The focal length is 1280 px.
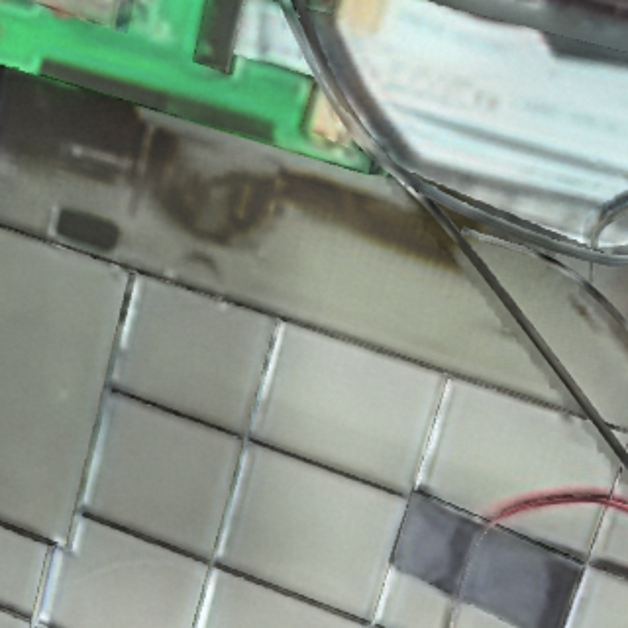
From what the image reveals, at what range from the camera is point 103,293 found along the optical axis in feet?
0.619

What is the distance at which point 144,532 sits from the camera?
0.624 feet

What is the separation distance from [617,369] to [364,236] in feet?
0.124

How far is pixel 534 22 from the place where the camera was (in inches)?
6.58

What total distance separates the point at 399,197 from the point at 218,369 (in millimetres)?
36

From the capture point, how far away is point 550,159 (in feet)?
0.519

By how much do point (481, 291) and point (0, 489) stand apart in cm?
8.1

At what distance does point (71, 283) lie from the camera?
0.623ft

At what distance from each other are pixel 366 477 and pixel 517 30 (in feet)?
0.206

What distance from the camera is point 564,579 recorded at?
171mm

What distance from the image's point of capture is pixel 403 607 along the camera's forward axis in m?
0.179

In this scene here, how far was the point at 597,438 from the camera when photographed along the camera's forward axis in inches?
6.66

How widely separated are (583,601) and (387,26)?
7.9 centimetres

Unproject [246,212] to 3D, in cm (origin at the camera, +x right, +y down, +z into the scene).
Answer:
(-1.0, -1.4, 18.1)

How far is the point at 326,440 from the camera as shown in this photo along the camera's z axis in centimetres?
18.0

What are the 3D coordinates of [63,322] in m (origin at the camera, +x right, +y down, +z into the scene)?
(-0.037, 0.001, 0.191)

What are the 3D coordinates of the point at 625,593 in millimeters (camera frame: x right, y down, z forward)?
(41, 37, 170)
